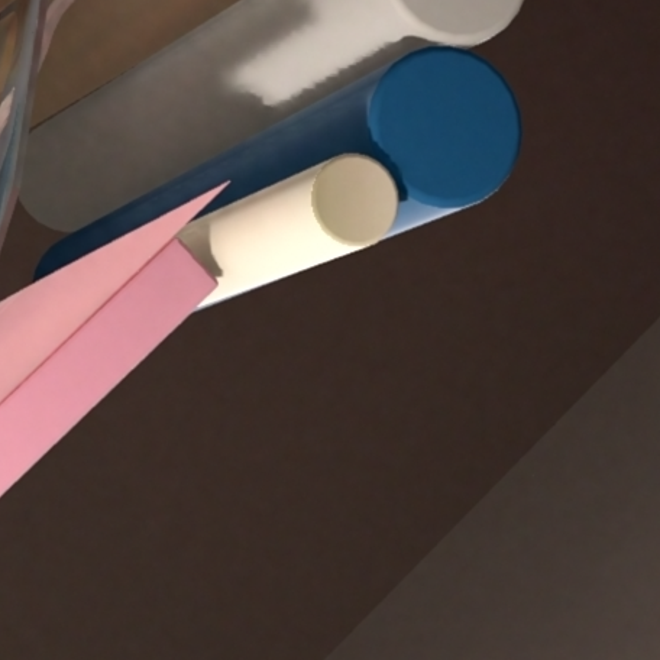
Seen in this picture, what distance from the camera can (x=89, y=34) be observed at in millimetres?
1615

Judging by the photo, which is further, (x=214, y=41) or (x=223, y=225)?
(x=214, y=41)

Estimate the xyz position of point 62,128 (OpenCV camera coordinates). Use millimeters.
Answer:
(-130, -98, 1709)

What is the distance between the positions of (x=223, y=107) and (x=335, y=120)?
0.562 ft

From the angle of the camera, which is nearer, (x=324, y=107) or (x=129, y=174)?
(x=324, y=107)

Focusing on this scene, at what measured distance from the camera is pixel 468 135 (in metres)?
1.28

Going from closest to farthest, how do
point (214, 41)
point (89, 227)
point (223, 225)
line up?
point (223, 225) < point (214, 41) < point (89, 227)

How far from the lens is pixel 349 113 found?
1.30 m

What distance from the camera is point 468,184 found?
1.28m

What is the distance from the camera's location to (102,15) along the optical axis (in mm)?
1592

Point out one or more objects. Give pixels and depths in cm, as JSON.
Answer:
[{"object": "cream cylinder", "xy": [235, 239], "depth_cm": 135.3}]

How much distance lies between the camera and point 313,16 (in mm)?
1352

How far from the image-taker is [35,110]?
173.8cm

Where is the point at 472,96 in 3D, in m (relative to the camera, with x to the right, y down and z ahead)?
(0.052, -0.085, 1.287)

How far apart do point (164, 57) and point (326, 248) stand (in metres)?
0.30

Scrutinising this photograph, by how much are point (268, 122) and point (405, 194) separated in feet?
0.66

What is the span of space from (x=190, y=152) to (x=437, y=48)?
11.56 inches

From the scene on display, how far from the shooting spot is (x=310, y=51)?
1.37m
